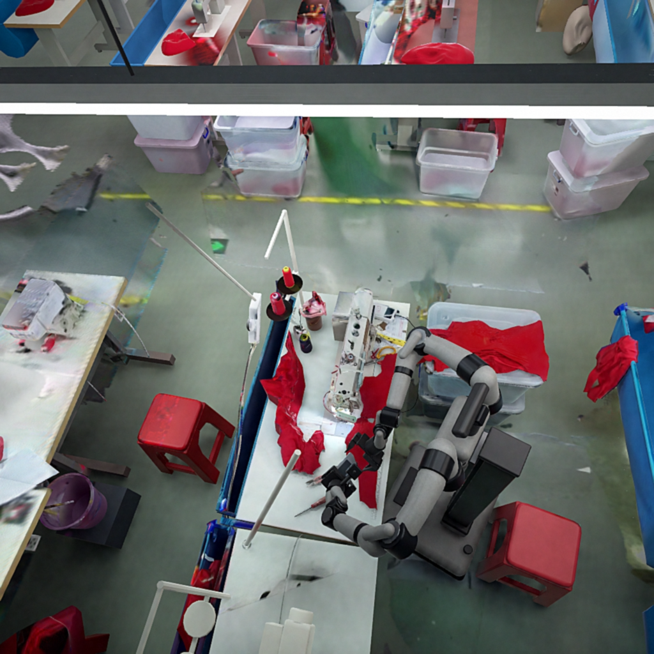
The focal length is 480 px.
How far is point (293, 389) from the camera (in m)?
2.057
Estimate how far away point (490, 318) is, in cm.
236.3
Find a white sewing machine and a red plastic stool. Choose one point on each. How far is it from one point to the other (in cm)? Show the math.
White sewing machine: pixel (340, 393), depth ≈ 185.2 cm
Red plastic stool: pixel (555, 562), depth ≈ 197.7 cm
Difference in the image plane ≈ 113.3 cm
Depth difference = 197.7 - 185.2 = 12.5 cm
Total distance = sqrt(difference in the image plane^2 + depth difference^2) = sqrt(113.3^2 + 12.5^2) = 114.0 cm
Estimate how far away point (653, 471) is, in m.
1.822
